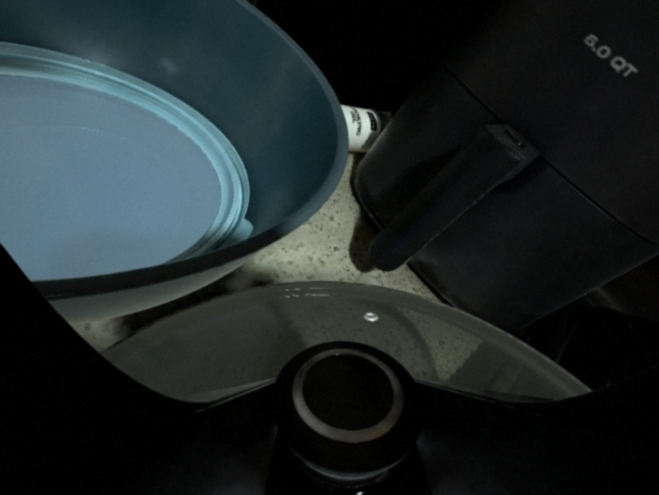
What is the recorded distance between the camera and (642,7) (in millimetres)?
189

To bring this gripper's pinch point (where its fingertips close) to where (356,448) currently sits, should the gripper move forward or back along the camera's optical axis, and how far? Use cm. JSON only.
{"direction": "back", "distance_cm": 3.2}

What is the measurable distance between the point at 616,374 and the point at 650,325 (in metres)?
0.123

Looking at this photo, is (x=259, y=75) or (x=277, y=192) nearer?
(x=277, y=192)

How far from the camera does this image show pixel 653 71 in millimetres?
192

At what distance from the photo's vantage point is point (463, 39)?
0.268m

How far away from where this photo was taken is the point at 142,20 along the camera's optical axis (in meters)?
0.263

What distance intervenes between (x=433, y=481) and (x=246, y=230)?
168 millimetres

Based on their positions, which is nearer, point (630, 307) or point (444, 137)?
point (444, 137)

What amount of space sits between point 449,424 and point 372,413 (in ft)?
0.072

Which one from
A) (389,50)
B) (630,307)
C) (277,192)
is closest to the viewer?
(277,192)

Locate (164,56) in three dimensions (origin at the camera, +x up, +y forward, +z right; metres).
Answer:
(0.160, 0.276, -0.138)

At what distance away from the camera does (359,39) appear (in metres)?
0.370

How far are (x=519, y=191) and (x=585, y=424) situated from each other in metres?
0.252

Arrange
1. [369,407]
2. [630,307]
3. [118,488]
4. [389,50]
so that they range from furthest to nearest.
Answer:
[389,50] > [630,307] > [369,407] > [118,488]

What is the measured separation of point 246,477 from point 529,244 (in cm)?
26.4

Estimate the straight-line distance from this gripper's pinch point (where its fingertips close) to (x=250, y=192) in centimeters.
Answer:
17.8

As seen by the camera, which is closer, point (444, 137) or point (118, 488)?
point (118, 488)

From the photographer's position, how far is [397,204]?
1.086ft

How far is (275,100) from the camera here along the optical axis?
26.2 centimetres

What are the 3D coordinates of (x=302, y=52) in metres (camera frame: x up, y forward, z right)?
(0.144, 0.244, -0.020)

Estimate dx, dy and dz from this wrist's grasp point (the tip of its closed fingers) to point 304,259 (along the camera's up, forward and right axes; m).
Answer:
(0.039, 0.176, -0.027)

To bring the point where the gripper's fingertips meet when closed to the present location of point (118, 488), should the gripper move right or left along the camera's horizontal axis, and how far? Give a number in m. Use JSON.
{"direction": "left", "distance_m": 0.024}

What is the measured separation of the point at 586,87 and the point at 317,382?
0.823ft

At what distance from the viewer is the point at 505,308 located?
0.299 meters

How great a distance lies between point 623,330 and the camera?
347 mm

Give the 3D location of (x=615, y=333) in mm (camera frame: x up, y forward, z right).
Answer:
(-90, 348, 302)
